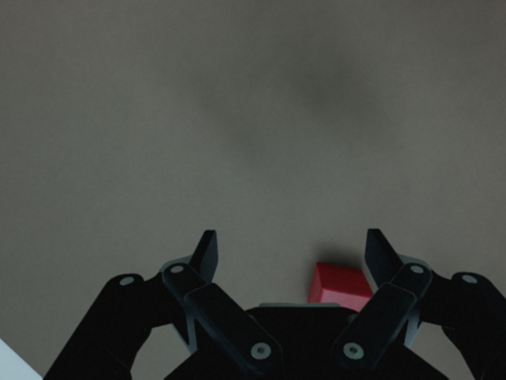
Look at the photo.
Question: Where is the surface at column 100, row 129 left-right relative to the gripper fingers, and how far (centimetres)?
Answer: 17.9 to the left

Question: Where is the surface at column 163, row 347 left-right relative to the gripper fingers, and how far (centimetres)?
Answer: 14.1 to the left

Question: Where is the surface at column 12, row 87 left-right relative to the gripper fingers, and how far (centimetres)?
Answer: 25.8 to the left

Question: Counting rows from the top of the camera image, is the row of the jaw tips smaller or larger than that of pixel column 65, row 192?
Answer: larger

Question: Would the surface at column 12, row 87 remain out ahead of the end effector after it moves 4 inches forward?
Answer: yep

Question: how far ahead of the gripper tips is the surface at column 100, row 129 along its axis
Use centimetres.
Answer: 12.6

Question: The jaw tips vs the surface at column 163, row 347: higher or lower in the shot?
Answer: higher

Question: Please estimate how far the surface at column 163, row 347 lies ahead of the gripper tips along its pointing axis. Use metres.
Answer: 0.099

